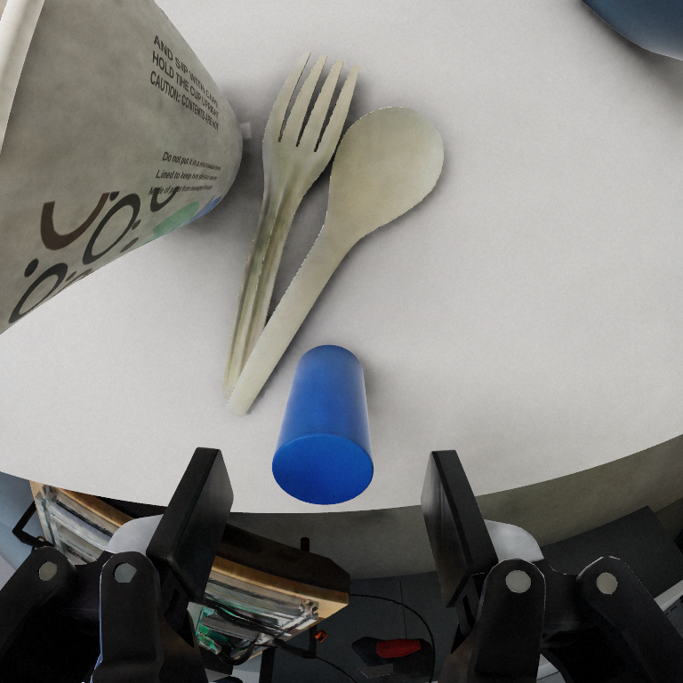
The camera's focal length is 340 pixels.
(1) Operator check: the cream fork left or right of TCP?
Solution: Left, as far as I can tell.
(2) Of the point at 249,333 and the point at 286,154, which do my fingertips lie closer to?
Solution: The point at 249,333 is nearer.
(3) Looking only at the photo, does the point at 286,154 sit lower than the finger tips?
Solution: No.
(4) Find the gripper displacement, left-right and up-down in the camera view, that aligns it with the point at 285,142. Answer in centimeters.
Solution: 1cm left and 9cm up, then it's aligned.
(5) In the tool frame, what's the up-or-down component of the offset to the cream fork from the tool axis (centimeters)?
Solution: 8cm up in the tool frame.
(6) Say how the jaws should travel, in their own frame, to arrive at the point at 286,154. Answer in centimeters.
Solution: You'd move 1cm left, 9cm up and 5cm forward.
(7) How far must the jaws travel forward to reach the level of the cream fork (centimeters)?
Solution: 5cm from the fingertips.
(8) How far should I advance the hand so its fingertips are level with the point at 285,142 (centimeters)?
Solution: Roughly 4cm.
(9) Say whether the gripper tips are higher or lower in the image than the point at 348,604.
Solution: In the image, the gripper tips appear higher than the point at 348,604.
